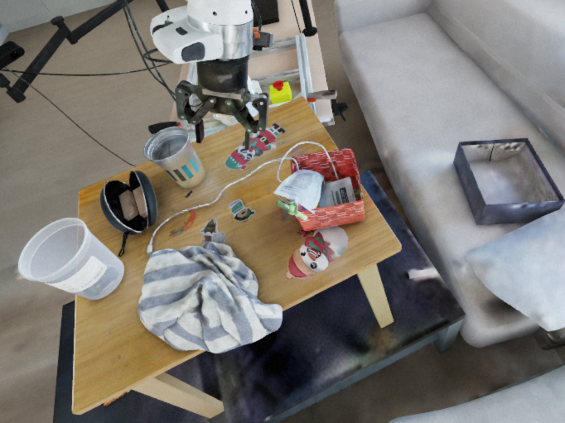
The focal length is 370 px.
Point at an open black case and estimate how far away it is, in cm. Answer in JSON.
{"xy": [116, 187], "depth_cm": 85.8}
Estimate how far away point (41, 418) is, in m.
1.46
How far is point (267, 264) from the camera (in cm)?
69.8
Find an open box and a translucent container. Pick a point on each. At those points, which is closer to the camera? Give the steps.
Open box: at (519, 171), depth ≈ 142.9 cm
Translucent container: at (55, 250), depth ≈ 68.9 cm
Compare the depths: 68.9 < 142.9
Closer: translucent container
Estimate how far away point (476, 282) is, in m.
1.19
